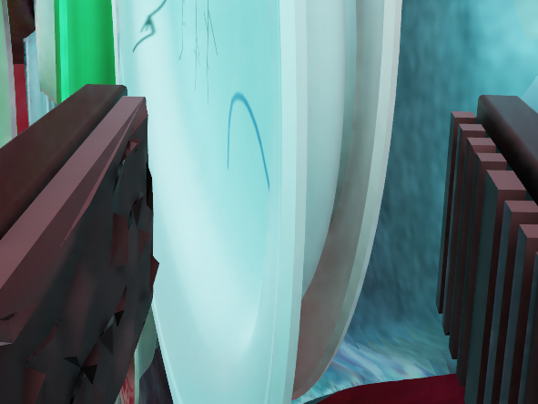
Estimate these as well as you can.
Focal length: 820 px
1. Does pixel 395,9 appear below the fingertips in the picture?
No.
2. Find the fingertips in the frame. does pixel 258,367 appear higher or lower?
Pixel 258,367 is lower in the frame.
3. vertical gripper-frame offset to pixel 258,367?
Just 3.4 cm down.
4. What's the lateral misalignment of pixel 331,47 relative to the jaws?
For pixel 331,47: 0.4 cm to the right.
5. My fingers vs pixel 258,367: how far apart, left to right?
It's 0.7 cm to the left.
